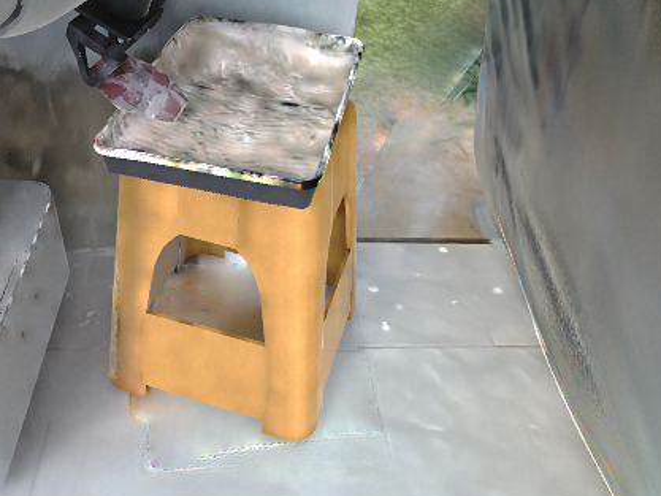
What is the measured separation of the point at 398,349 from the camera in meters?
1.216

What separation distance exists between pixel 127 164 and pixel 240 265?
61.4cm

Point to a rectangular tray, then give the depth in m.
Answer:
(248, 189), 0.738 m

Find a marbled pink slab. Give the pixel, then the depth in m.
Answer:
(137, 95), 0.781 m

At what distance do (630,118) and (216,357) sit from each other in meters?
0.649

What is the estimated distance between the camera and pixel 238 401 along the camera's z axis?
102.2 centimetres

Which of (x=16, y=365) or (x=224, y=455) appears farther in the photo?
(x=224, y=455)

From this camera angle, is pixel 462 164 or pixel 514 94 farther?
pixel 462 164

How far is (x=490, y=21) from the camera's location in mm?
1257

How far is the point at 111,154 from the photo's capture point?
0.730 meters

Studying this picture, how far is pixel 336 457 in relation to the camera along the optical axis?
1031 mm

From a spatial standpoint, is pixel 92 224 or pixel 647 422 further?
pixel 92 224

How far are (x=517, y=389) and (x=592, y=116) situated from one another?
1.934 ft

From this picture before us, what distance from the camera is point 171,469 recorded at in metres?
0.981

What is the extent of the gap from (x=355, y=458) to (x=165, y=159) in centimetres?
58.5

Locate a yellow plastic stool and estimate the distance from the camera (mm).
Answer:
(286,243), 830 mm

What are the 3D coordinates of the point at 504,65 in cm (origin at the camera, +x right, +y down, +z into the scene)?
(30.9, -32.4, 114.4)

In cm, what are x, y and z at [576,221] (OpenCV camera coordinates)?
(30.9, -3.4, 81.9)

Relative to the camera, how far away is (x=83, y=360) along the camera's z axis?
111.3cm

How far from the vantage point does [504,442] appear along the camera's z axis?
3.572ft
